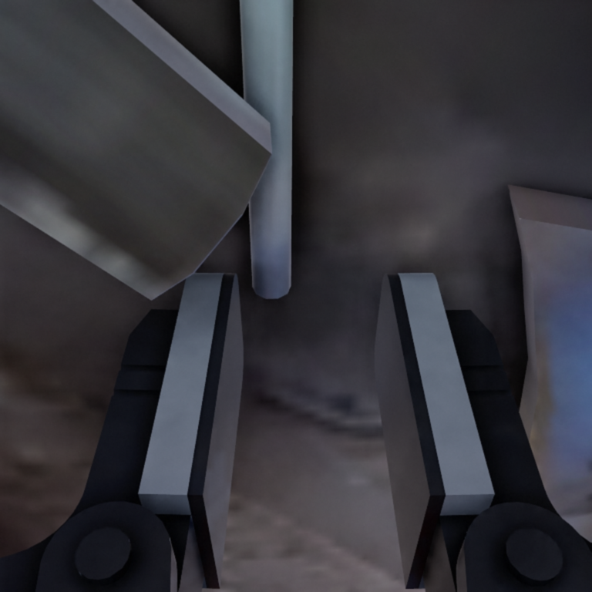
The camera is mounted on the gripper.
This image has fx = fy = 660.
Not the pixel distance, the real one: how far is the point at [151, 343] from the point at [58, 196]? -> 2.9 cm.
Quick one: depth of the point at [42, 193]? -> 6.4 cm.
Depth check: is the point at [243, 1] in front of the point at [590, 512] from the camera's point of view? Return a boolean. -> True
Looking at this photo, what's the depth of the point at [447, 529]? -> 6.9 cm.
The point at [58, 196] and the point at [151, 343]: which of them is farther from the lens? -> The point at [151, 343].
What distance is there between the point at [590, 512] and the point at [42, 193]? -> 13.4 cm.
